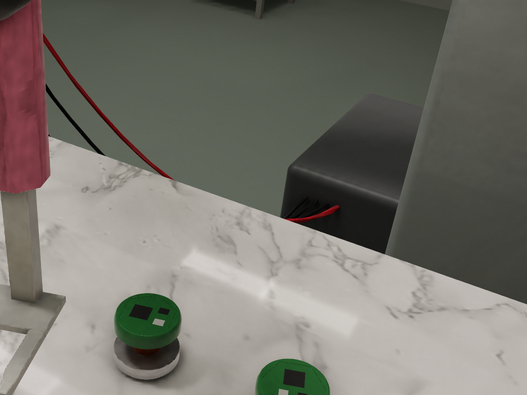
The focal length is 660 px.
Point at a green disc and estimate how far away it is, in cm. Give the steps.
Location: (154, 316)
Opposite edges: (147, 293), (147, 379)
Span in the image = 379 - 293 = 86 px
Actual span ≈ 4.0 cm
Depth = focal length · actual span / span in the image = 660 · 4.0 / 86 = 30.7 cm
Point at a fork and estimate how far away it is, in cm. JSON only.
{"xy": [14, 134], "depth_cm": 19.1}
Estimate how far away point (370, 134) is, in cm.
77.8
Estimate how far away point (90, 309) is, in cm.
35.3
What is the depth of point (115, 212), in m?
0.434
